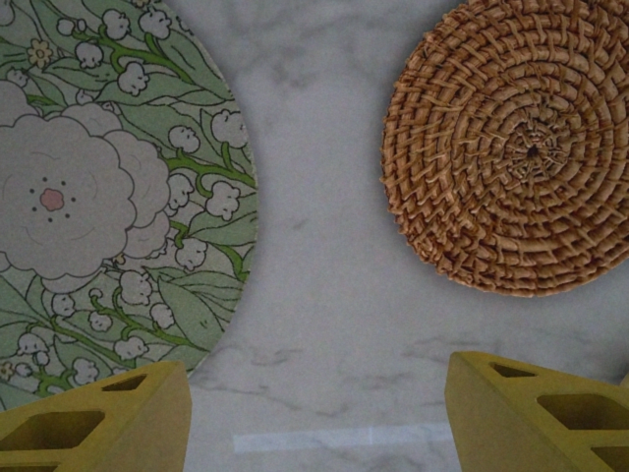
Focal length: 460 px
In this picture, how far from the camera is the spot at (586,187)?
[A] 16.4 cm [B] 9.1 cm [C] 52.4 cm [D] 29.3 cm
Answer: A
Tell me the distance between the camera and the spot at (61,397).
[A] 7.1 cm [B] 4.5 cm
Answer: A
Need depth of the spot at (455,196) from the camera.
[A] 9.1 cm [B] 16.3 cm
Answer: B
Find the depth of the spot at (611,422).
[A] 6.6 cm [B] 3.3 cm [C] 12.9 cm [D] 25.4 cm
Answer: A
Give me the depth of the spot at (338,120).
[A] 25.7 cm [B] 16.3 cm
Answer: B
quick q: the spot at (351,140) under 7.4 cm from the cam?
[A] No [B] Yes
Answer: A
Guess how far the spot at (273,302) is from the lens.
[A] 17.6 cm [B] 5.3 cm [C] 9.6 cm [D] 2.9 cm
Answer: A
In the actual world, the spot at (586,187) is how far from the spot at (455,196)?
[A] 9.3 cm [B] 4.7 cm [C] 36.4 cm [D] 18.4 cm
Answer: B
